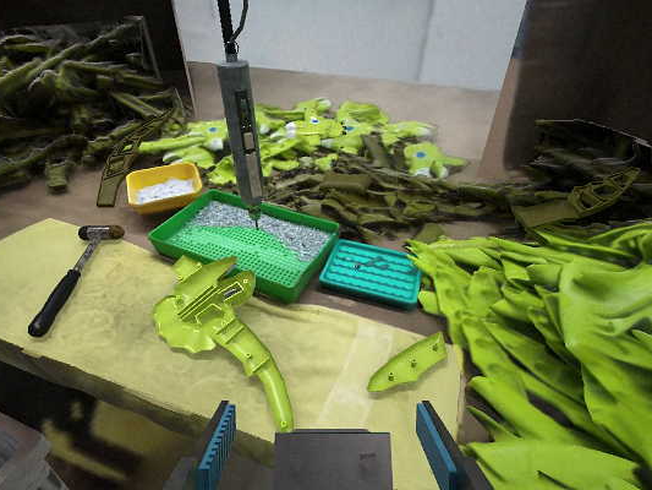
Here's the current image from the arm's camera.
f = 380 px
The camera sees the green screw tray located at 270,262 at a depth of fifty-four centimetres.
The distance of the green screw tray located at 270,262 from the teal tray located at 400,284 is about eighteen centimetres.
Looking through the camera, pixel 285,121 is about ninety-one centimetres away.
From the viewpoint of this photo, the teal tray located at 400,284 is fifty centimetres away.
